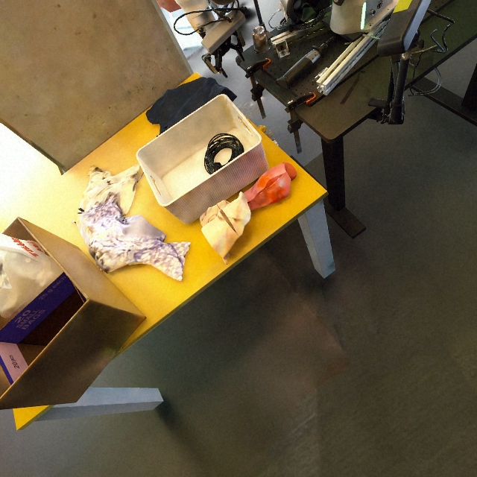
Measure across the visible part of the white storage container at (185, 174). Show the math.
Real size ≈ 39.2 cm
Edges: (153, 193), (252, 126)
Apparent size = √((252 − 153)² + (193 − 126)²) = 120 px
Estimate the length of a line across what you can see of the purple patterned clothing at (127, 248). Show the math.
Real size ≈ 21.6 cm
Edges: (115, 270), (144, 218)
Apparent size = √((144 − 115)² + (270 − 218)²) = 60 px
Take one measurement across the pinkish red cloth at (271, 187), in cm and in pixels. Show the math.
Real size ≈ 10.3 cm
Edges: (264, 173), (278, 201)
Apparent size = √((278 − 264)² + (201 − 173)²) = 31 px
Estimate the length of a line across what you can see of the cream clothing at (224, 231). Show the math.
Real size ≈ 15.2 cm
Edges: (208, 242), (250, 215)
Apparent size = √((250 − 208)² + (242 − 215)²) = 50 px
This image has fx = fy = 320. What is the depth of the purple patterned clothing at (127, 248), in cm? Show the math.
Distance = focal length × real size ÷ apparent size = 320 × 21.6 ÷ 60 = 115.2 cm
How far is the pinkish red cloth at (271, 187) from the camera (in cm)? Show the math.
Distance = focal length × real size ÷ apparent size = 320 × 10.3 ÷ 31 = 106.3 cm
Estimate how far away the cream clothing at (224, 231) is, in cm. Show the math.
Distance = focal length × real size ÷ apparent size = 320 × 15.2 ÷ 50 = 97.3 cm
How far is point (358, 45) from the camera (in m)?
1.03
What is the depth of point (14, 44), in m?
1.08
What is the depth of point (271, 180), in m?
1.02
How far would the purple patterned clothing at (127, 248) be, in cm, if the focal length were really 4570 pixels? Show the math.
Distance = focal length × real size ÷ apparent size = 4570 × 21.6 ÷ 60 = 1645.2 cm
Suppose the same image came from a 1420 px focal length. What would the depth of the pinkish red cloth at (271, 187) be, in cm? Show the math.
Distance = focal length × real size ÷ apparent size = 1420 × 10.3 ÷ 31 = 471.8 cm
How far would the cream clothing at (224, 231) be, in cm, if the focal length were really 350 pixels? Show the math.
Distance = focal length × real size ÷ apparent size = 350 × 15.2 ÷ 50 = 106.4 cm
